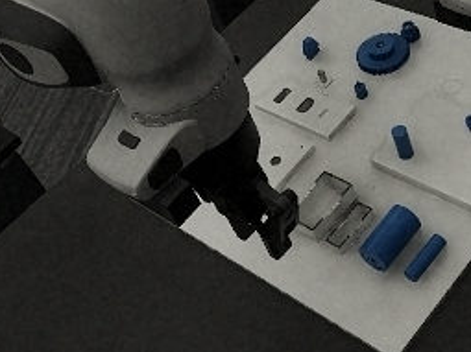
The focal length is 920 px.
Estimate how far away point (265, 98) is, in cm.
108.8
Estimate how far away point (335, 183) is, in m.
0.965
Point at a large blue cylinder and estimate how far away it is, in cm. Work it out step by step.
Position in the image: (386, 234)
Endpoints: (369, 264), (411, 210)
Apparent size = √((411 − 369)² + (264 − 210)²) = 68 px
Physical size ≈ 6.5 cm
Distance = focal length × physical size ÷ apparent size = 920 × 6.5 ÷ 68 = 87.9 cm
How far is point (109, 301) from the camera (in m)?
0.971
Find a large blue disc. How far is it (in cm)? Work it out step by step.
Position in the image: (374, 54)
Endpoints: (356, 54), (410, 54)
Apparent size = 410 − 356 = 54 px
Physical size ≈ 6.3 cm
Distance = focal length × physical size ÷ apparent size = 920 × 6.3 ÷ 54 = 107.3 cm
